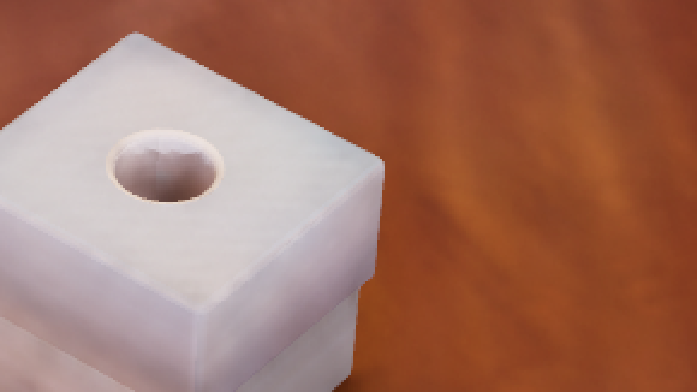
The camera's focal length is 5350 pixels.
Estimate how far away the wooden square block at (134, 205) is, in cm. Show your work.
True size ~ 3.6 cm
Edges: (0, 131), (326, 313)
Size in the image = sqrt((326 - 0)**2 + (313 - 131)**2) = 373 px
Depth = focal length * true size / size in the image = 5350 * 3.6 / 373 = 51.6 cm
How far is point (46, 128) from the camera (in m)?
0.51
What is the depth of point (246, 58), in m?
0.57
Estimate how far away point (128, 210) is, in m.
0.51
